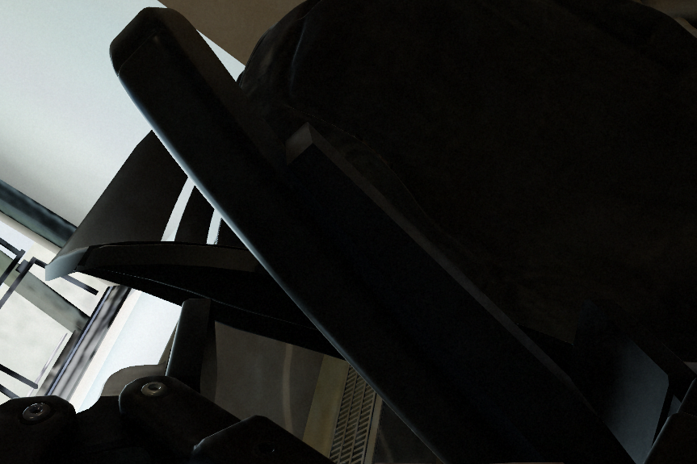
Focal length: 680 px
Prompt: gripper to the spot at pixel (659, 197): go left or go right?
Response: right

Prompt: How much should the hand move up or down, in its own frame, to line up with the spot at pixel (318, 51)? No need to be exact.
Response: 0.04 m up

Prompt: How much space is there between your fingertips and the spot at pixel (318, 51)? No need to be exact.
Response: 0.34 m

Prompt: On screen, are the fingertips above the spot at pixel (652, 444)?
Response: yes

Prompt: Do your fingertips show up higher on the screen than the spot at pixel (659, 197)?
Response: no

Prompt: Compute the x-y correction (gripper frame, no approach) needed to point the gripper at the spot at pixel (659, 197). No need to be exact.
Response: 0.24 m right, 0.05 m down

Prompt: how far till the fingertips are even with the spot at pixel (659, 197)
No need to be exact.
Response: 0.29 m

